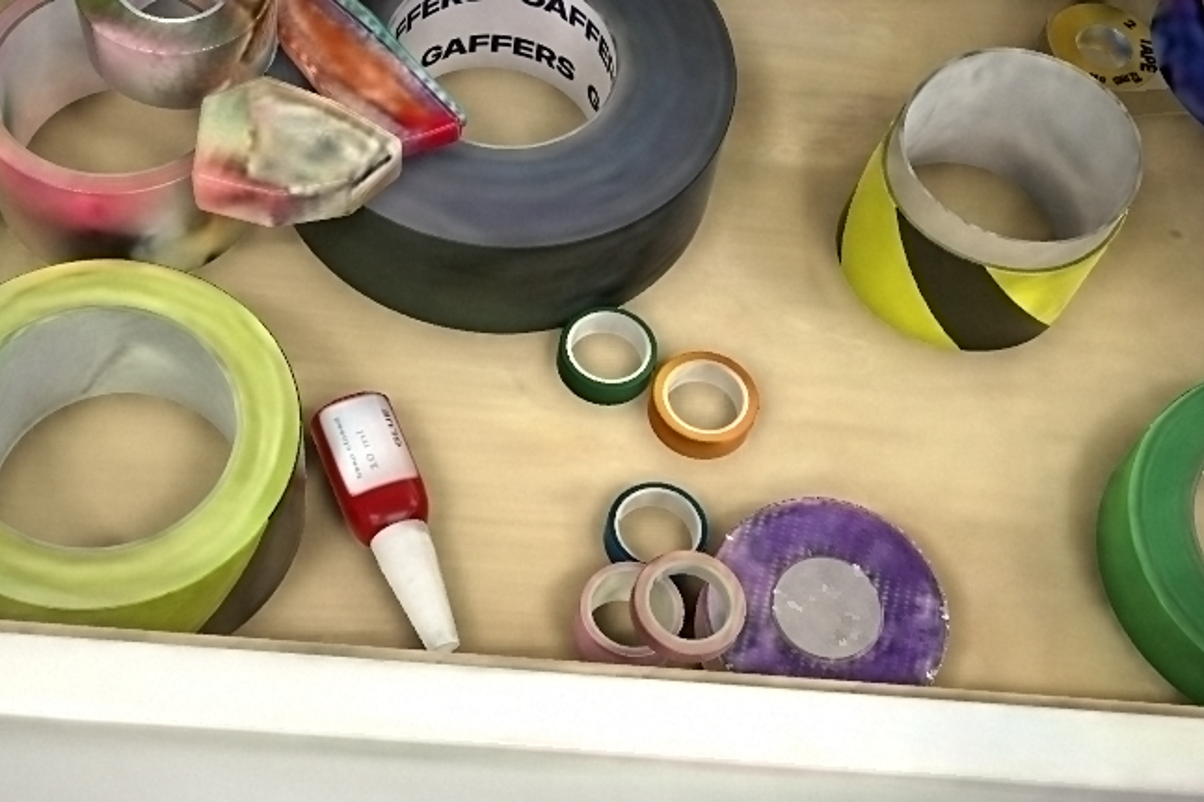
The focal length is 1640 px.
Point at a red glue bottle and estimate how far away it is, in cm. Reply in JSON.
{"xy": [380, 460], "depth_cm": 49.5}
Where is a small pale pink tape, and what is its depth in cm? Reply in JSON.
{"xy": [719, 575], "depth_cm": 48.0}
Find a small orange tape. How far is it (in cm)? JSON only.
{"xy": [709, 369], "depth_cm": 53.6}
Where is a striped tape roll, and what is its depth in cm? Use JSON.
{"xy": [905, 231], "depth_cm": 52.7}
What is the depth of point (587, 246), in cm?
51.0
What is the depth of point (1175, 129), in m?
0.611
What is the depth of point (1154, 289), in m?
0.576
